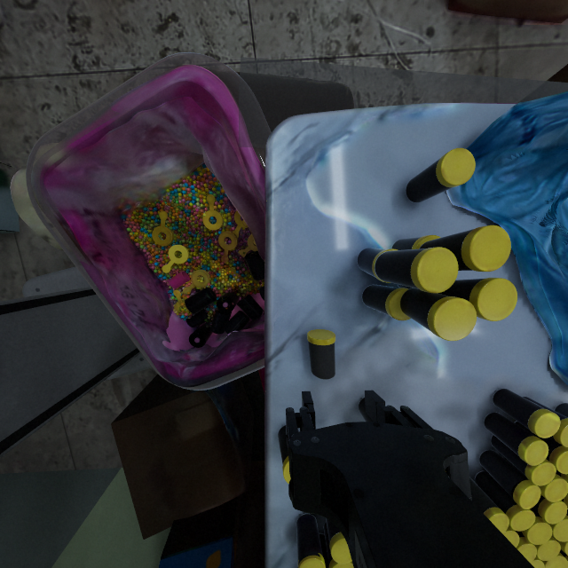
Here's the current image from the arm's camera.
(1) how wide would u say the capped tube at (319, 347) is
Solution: 2.8 centimetres
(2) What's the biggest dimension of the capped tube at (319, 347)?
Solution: 5.4 centimetres
